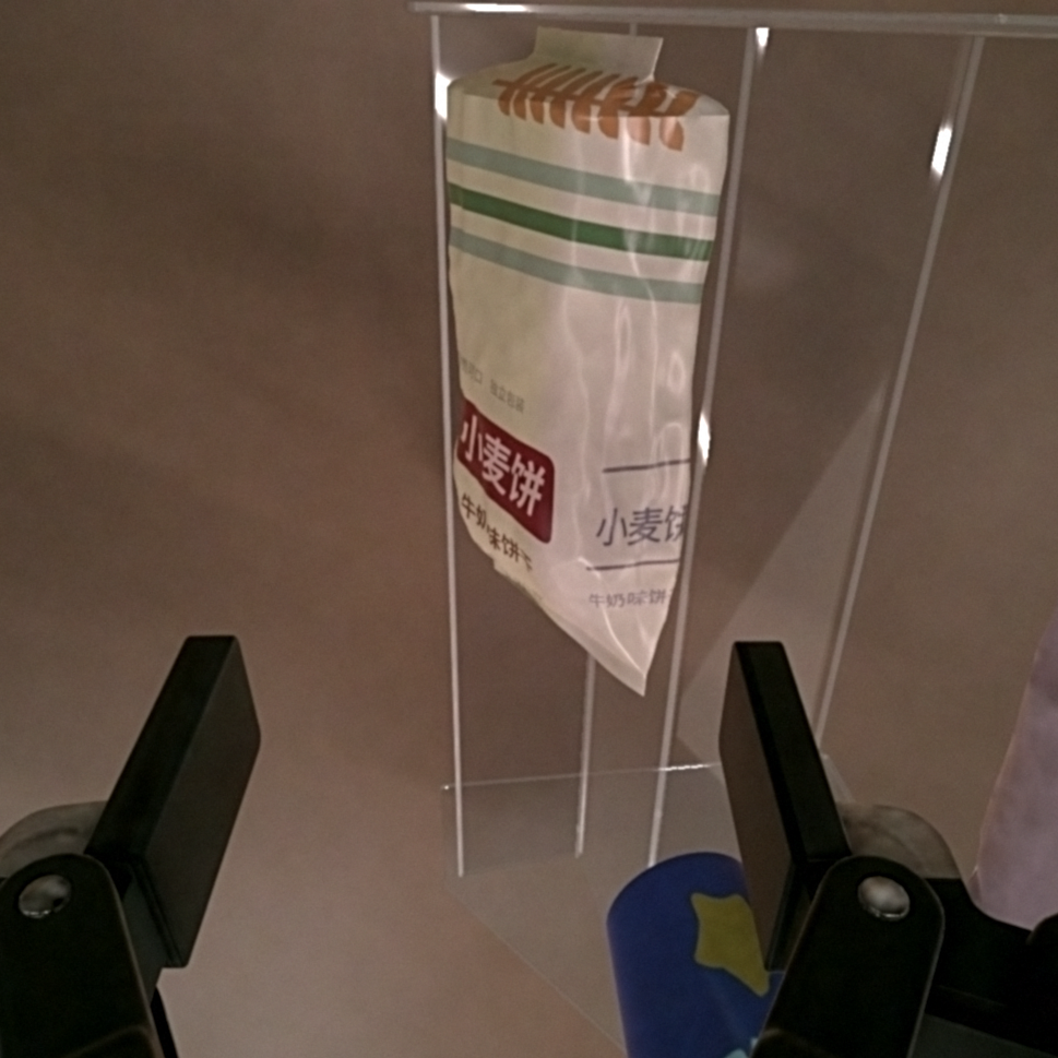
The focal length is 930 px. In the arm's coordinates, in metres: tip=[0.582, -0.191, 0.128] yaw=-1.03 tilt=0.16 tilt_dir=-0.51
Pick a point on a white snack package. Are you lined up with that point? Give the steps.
White snack package: pixel (585, 377)
Going straight down, the gripper lands at: (432, 296)
Gap right in the picture: about 0.029 m
Gap up in the picture: about 0.015 m (measured in the arm's xy plane; from this camera angle, the point appears below the landing spot)
Picture right, in the arm's axes = (cos(yaw), sin(yaw)) = (cos(-1.03), sin(-1.03)) = (0.515, -0.857)
Picture up, in the arm's axes = (-sin(yaw), cos(yaw)) = (0.857, 0.515)
Move = gap right * picture right + gap up * picture up = 0.029 * (0.515, -0.857) + 0.015 * (0.857, 0.515) = (0.028, -0.017) m
Target = tip + move = (0.582, -0.191) + (0.028, -0.017) = (0.610, -0.208) m
Length of the move = sqrt(0.028^2 + (-0.017)^2) = 0.033 m
Lined up (within 0.02 m)? 0.033 >= 0.02, so no
